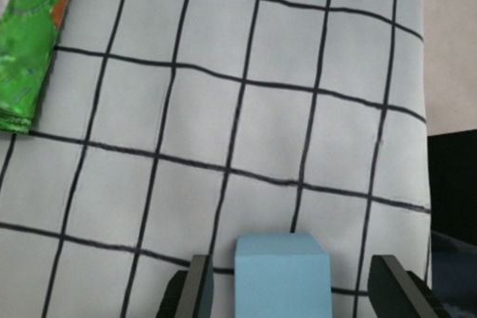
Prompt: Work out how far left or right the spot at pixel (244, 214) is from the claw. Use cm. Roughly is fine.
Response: Measured left/right from the fingertips, the spot at pixel (244, 214) sits 2 centimeters to the left.

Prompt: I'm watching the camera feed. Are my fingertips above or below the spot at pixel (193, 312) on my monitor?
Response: The fingertips appear above the spot at pixel (193, 312) in the image.

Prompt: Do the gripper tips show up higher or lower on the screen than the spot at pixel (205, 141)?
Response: In the shot, the gripper tips appear lower than the spot at pixel (205, 141).

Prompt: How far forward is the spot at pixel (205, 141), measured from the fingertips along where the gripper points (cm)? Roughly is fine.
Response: Projected onto the approach axis, the distance from the fingertips to the spot at pixel (205, 141) comes to 4 centimeters.

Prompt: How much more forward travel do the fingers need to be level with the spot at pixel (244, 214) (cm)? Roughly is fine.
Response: In the pointing direction, the distance still to close between the jaws and the spot at pixel (244, 214) is 3 centimeters.

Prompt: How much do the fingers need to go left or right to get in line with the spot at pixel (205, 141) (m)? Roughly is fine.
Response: Measured sideways from the fingers, the position of the spot at pixel (205, 141) is 0.04 meters to the left.

